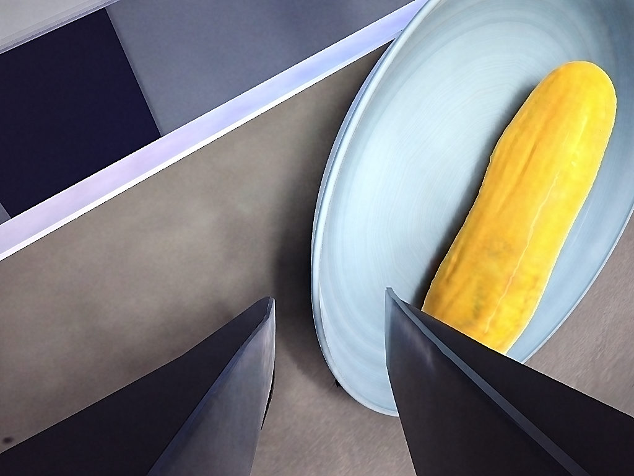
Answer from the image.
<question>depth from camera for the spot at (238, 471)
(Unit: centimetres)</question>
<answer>~7.1 cm</answer>
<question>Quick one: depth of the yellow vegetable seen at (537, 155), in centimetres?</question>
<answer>~14.9 cm</answer>
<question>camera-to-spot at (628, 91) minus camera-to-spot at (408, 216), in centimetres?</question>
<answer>~2.5 cm</answer>
